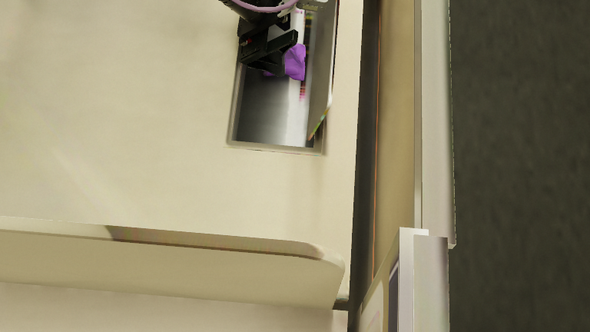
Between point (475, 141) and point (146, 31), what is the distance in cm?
106.6

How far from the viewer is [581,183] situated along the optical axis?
5.624ft

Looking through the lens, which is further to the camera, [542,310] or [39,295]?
[542,310]

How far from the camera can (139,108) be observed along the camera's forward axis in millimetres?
923

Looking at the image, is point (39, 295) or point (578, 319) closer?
point (39, 295)

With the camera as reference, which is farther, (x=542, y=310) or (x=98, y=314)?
(x=542, y=310)

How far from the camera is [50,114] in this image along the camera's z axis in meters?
0.913

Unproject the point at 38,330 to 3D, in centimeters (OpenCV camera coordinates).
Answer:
(-31.0, 19.8, 78.2)

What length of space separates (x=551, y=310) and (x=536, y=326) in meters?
0.057

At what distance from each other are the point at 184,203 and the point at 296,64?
0.306m

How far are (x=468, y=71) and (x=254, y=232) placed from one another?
1.209 m

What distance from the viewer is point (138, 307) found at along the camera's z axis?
798mm

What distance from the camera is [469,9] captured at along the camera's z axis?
196.0 centimetres

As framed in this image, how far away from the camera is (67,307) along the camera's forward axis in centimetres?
79.5

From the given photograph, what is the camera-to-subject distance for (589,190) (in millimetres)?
1706

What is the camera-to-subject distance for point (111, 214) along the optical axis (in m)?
0.851

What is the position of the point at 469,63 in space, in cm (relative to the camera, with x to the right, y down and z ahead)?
(50.5, -29.7, 187.3)

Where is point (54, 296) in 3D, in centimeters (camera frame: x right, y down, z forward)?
(-29.8, 16.1, 80.1)

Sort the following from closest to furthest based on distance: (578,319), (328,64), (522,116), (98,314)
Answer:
(98,314) < (328,64) < (578,319) < (522,116)

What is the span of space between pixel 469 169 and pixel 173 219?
3.522 feet

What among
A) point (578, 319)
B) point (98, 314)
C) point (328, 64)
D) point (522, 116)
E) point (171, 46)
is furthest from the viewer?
point (522, 116)

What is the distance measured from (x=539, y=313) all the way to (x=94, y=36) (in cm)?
119.6

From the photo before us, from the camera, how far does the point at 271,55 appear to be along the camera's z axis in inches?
37.48
